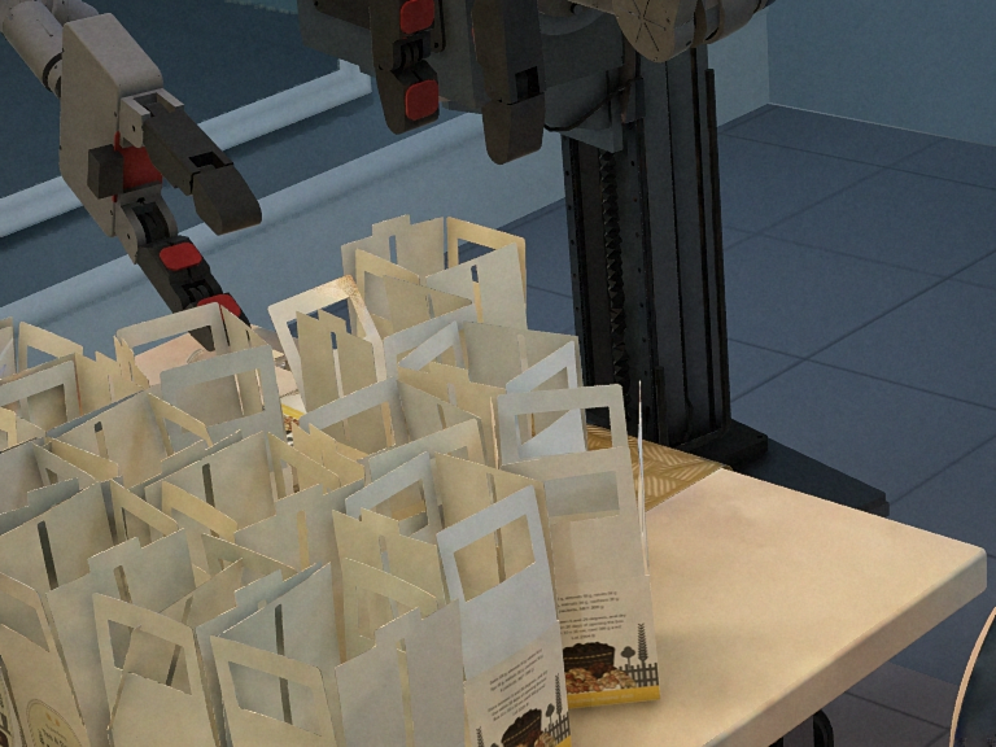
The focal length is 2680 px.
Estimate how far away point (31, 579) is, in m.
1.812
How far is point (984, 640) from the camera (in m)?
1.527
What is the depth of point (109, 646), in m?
1.710
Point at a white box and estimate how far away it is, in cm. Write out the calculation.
Location: (617, 641)
Edge pixels: (564, 389), (593, 706)
Size in pixels = sqrt((593 - 564)^2 + (706 - 389)^2) = 318 px
True size: about 22.8 cm
Depth = focal length * true size / size in pixels = 2680 * 22.8 / 318 = 192.2 cm
